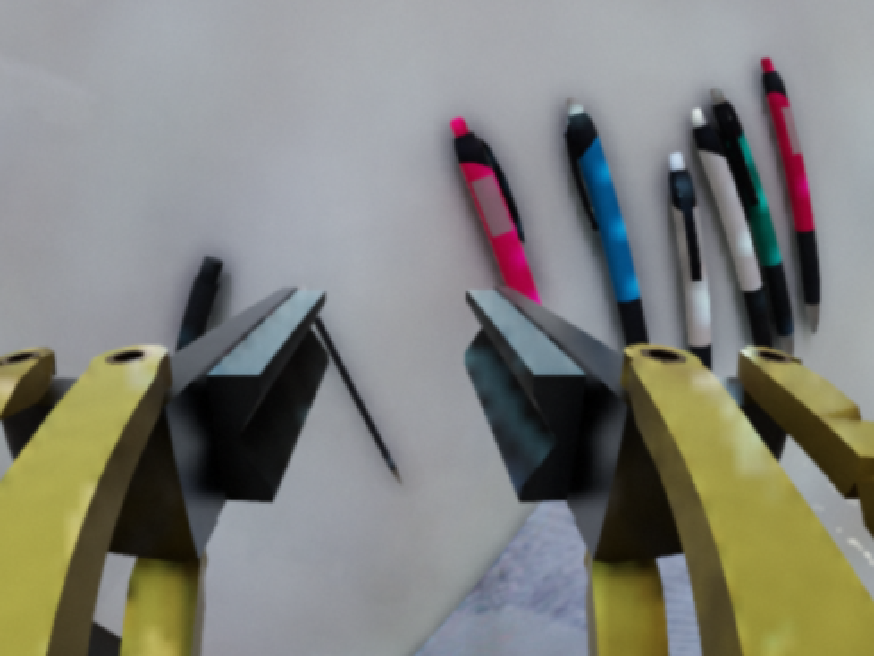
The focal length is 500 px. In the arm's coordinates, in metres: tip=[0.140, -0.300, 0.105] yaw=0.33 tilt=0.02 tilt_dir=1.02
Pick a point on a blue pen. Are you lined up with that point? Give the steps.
Blue pen: pixel (590, 151)
Where the gripper would land: (393, 288)
Error right in the image: about 0.074 m
Error up in the image: about 0.057 m
Image right, in the arm's axes = (cos(yaw), sin(yaw)) = (cos(0.33), sin(0.33)) = (0.946, 0.324)
Image up, in the arm's axes = (-sin(yaw), cos(yaw)) = (-0.324, 0.946)
Move = error right * image right + error up * image up = 0.074 * (0.946, 0.324) + 0.057 * (-0.324, 0.946) = (0.052, 0.078) m
New position = tip + move = (0.140, -0.300) + (0.052, 0.078) = (0.192, -0.222) m
Distance to move = sqrt(0.052^2 + 0.078^2) = 0.094 m
Lined up (within 0.02 m)? 0.094 >= 0.02, so no
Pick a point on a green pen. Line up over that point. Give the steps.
Green pen: pixel (776, 276)
Where the gripper would land: (393, 288)
Error right in the image: about 0.177 m
Error up in the image: about 0.014 m
Image right, in the arm's axes = (cos(yaw), sin(yaw)) = (cos(0.33), sin(0.33)) = (0.946, 0.324)
Image up, in the arm's axes = (-sin(yaw), cos(yaw)) = (-0.324, 0.946)
Move = error right * image right + error up * image up = 0.177 * (0.946, 0.324) + 0.014 * (-0.324, 0.946) = (0.163, 0.071) m
New position = tip + move = (0.140, -0.300) + (0.163, 0.071) = (0.303, -0.229) m
Distance to move = sqrt(0.163^2 + 0.071^2) = 0.178 m
Lined up already (within 0.02 m)? 0.178 >= 0.02, so no
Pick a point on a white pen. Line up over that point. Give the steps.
White pen: pixel (687, 240)
Where the gripper would land: (393, 288)
Error right in the image: about 0.120 m
Error up in the image: about 0.026 m
Image right, in the arm's axes = (cos(yaw), sin(yaw)) = (cos(0.33), sin(0.33)) = (0.946, 0.324)
Image up, in the arm's axes = (-sin(yaw), cos(yaw)) = (-0.324, 0.946)
Move = error right * image right + error up * image up = 0.120 * (0.946, 0.324) + 0.026 * (-0.324, 0.946) = (0.105, 0.063) m
New position = tip + move = (0.140, -0.300) + (0.105, 0.063) = (0.245, -0.237) m
Distance to move = sqrt(0.105^2 + 0.063^2) = 0.122 m
Lined up already (within 0.02 m)? 0.122 >= 0.02, so no
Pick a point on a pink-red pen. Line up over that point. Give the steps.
Pink-red pen: pixel (803, 204)
Where the gripper would land: (393, 288)
Error right in the image: about 0.192 m
Error up in the image: about 0.049 m
Image right, in the arm's axes = (cos(yaw), sin(yaw)) = (cos(0.33), sin(0.33)) = (0.946, 0.324)
Image up, in the arm's axes = (-sin(yaw), cos(yaw)) = (-0.324, 0.946)
Move = error right * image right + error up * image up = 0.192 * (0.946, 0.324) + 0.049 * (-0.324, 0.946) = (0.166, 0.109) m
New position = tip + move = (0.140, -0.300) + (0.166, 0.109) = (0.306, -0.191) m
Distance to move = sqrt(0.166^2 + 0.109^2) = 0.199 m
Lined up already (within 0.02 m)? 0.199 >= 0.02, so no
